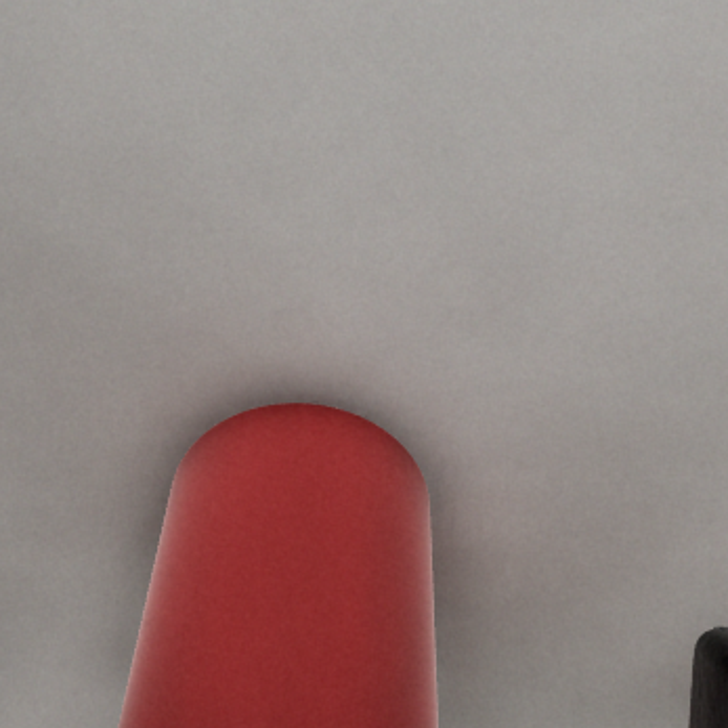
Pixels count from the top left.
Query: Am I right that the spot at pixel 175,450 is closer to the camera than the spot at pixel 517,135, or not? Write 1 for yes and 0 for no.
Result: 0
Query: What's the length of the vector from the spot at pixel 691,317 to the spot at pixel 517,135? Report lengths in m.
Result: 0.026 metres
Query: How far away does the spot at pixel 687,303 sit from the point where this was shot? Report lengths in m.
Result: 0.122 metres
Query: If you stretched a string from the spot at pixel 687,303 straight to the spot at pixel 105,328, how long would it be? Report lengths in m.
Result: 0.057 metres
